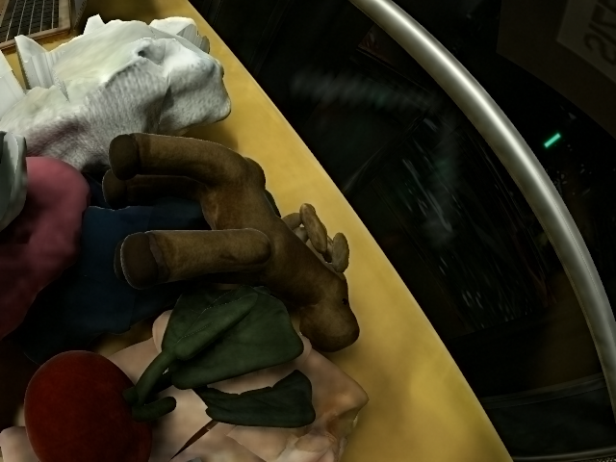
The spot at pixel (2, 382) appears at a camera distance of 12.1 centimeters.
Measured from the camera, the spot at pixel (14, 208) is 10.3 centimeters away.
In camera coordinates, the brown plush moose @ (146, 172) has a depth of 16.5 centimeters.
